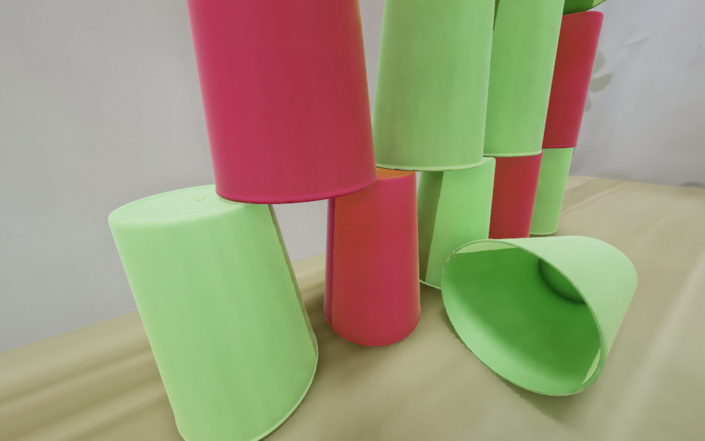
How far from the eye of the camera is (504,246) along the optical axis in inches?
4.62

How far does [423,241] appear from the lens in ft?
0.470

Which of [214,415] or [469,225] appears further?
[469,225]

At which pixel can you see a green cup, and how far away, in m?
(501,302), 0.126 m

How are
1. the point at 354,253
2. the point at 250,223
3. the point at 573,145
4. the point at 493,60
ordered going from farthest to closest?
the point at 573,145
the point at 493,60
the point at 354,253
the point at 250,223

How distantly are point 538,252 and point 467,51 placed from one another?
0.259 feet

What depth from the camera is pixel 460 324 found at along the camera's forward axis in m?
0.113

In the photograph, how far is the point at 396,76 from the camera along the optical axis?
0.089 metres

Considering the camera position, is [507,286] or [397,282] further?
[507,286]

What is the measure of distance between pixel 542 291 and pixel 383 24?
0.176 meters

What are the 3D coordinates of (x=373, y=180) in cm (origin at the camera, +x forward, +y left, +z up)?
(7.4, -0.7, 1.4)

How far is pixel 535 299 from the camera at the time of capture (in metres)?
0.131

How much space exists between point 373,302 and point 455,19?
0.117 metres

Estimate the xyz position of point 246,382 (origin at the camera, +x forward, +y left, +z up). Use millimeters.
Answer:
(69, 35, -53)

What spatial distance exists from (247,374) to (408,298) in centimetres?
7.4

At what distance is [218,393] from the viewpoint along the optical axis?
6.7cm

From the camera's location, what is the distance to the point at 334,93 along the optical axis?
55 millimetres

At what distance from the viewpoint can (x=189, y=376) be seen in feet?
0.209
